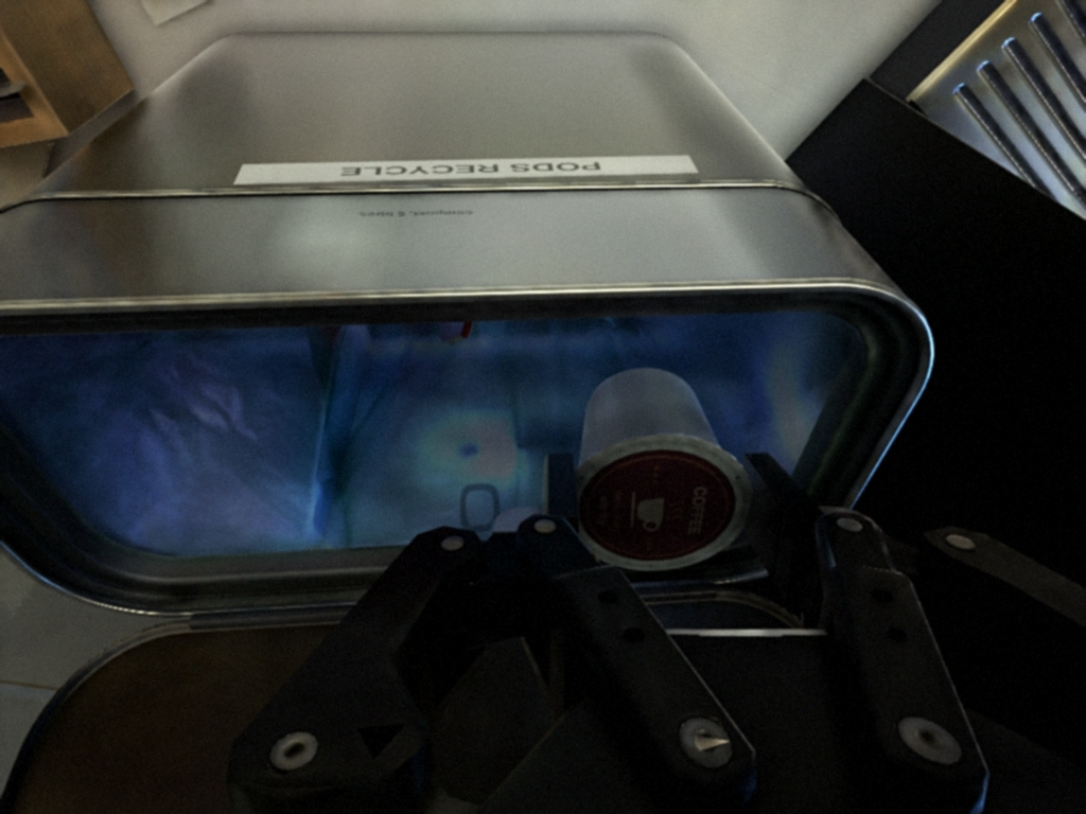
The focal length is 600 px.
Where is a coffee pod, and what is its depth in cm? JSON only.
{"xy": [629, 470], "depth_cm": 15.4}
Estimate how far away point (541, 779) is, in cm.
7.3
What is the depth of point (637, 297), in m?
0.126
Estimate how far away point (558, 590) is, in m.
0.097
